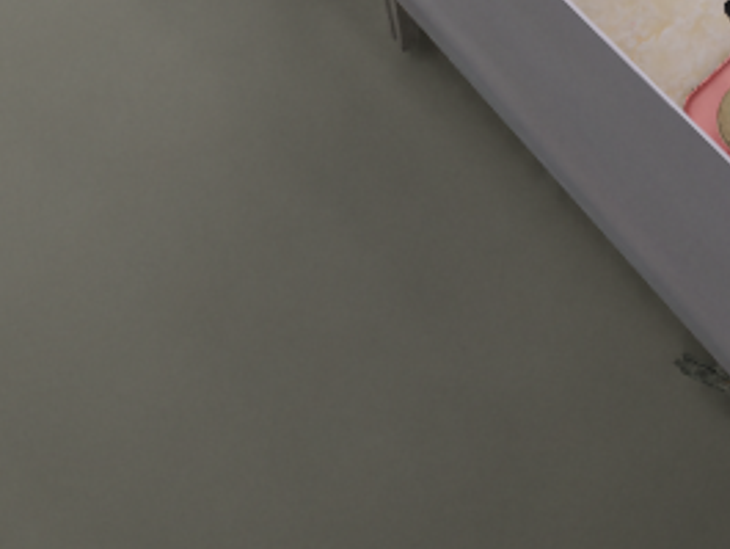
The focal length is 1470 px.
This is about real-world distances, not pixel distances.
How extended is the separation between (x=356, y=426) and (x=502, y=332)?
12.25 inches

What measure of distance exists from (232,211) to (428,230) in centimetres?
35.2

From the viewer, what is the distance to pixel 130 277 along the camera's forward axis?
8.732 ft

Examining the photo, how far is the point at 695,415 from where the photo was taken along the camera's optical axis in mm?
2617

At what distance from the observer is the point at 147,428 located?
2664mm

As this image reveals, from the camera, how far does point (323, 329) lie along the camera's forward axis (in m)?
2.646

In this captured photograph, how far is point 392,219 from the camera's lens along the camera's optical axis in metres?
2.637

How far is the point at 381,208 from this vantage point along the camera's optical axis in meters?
2.638

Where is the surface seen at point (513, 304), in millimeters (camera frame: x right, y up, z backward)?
(268, -54, -2629)

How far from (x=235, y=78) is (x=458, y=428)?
745mm

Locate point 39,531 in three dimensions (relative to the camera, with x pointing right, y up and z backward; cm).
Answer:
(-57.8, -45.7, -267.7)

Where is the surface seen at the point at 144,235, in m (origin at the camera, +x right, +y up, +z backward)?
(-0.393, 0.070, -2.659)

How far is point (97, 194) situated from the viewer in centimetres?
266.2

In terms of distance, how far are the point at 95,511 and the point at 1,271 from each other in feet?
1.509

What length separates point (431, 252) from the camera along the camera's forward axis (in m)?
2.635

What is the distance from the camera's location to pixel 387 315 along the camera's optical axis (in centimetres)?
264.0
